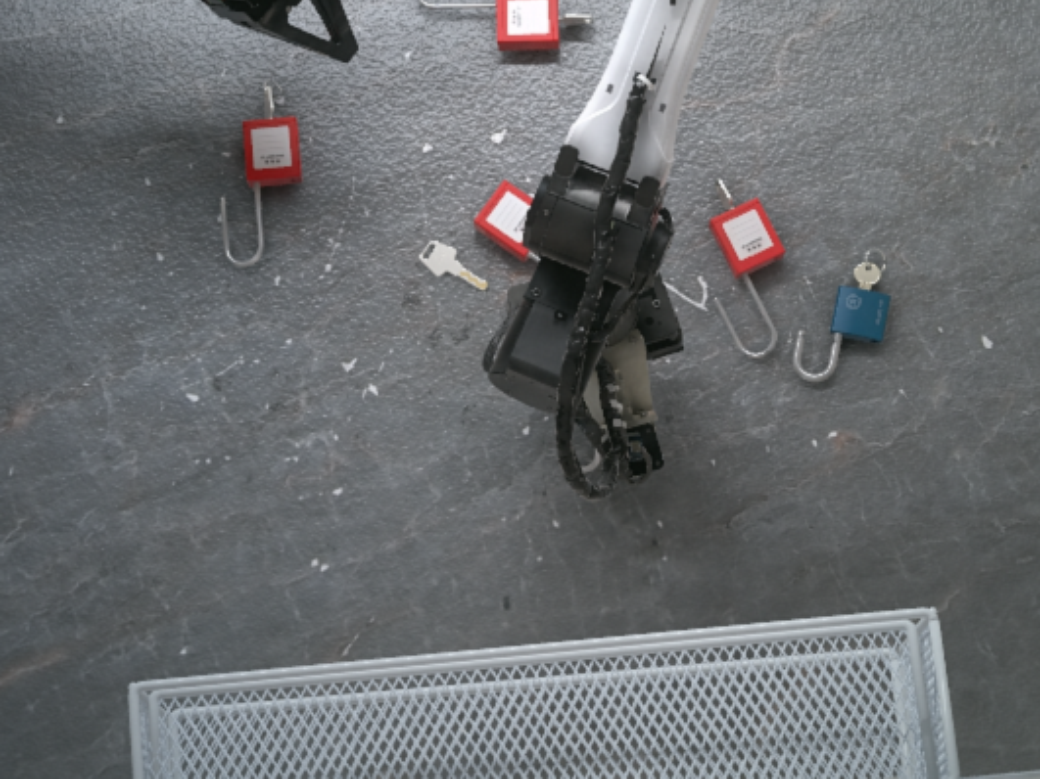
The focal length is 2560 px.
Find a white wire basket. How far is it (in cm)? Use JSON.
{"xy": [155, 723], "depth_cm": 138.3}
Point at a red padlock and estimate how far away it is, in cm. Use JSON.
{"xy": [527, 10], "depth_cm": 185.7}
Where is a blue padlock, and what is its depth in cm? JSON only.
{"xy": [850, 314], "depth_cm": 181.9}
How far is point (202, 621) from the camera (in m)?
1.769
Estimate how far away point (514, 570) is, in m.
1.783
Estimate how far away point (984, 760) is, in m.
1.763
